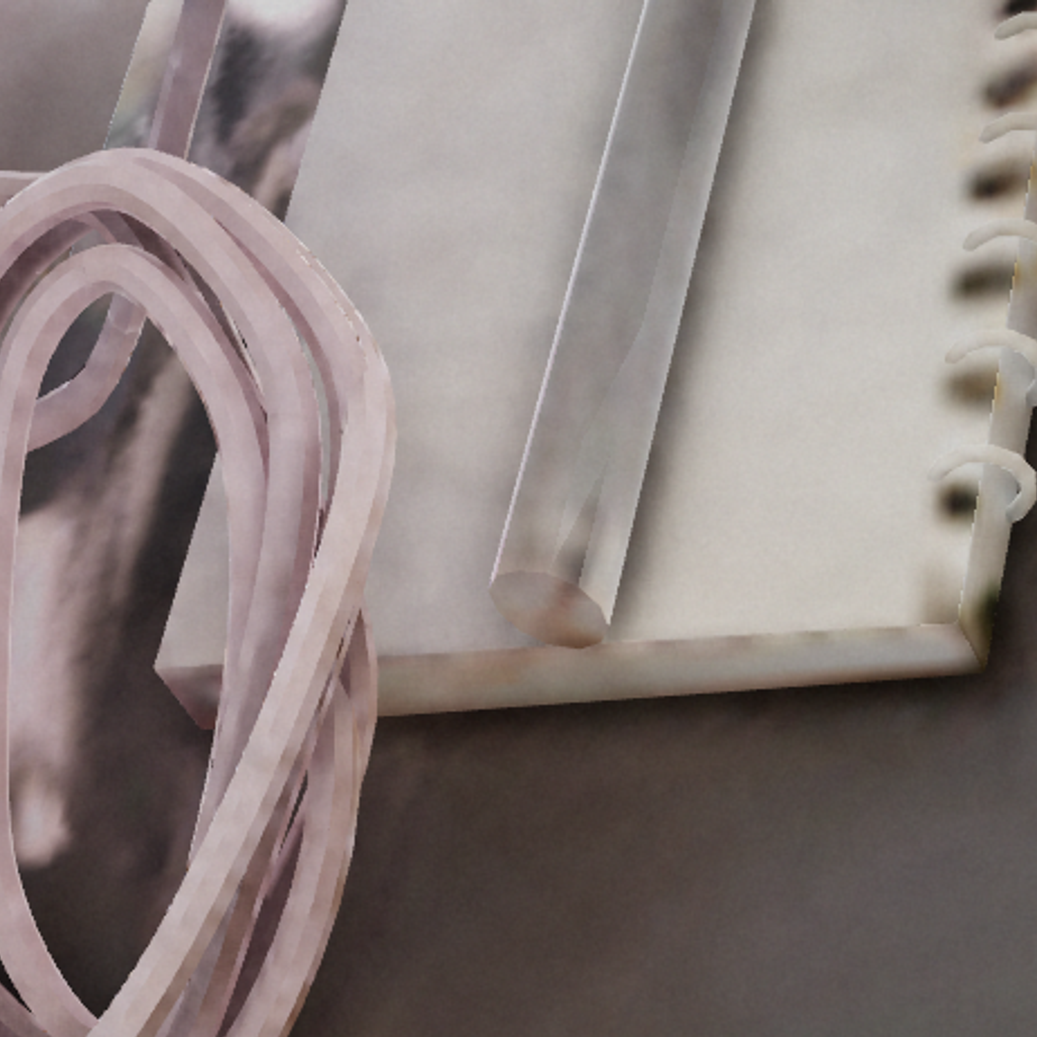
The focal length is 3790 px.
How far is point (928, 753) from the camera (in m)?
0.298
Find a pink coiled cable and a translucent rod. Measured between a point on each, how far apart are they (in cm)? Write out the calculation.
Pink coiled cable: at (216, 928), depth ≈ 27.7 cm
Translucent rod: at (553, 595), depth ≈ 30.4 cm
Difference across the image ≈ 3.4 cm
Depth difference = 30.4 - 27.7 = 2.7 cm
Total distance = √(difference across the image² + depth difference²) = √(3.4² + 2.7²) = 4.3 cm
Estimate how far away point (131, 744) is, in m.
0.336
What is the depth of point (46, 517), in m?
0.362
